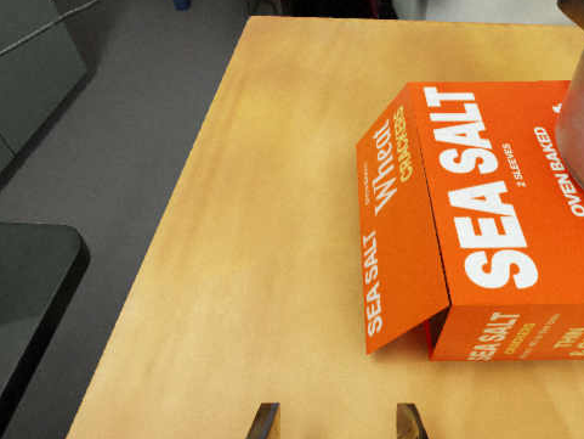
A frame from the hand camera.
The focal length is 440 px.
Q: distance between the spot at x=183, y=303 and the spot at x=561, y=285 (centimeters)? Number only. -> 17
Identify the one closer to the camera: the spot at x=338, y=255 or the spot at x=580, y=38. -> spot at x=338, y=255
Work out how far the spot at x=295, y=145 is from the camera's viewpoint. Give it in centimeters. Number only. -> 30
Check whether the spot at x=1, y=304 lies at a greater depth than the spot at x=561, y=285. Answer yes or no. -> yes
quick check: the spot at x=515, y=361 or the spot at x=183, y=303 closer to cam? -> spot at x=515, y=361
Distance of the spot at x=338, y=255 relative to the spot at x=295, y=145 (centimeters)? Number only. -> 9
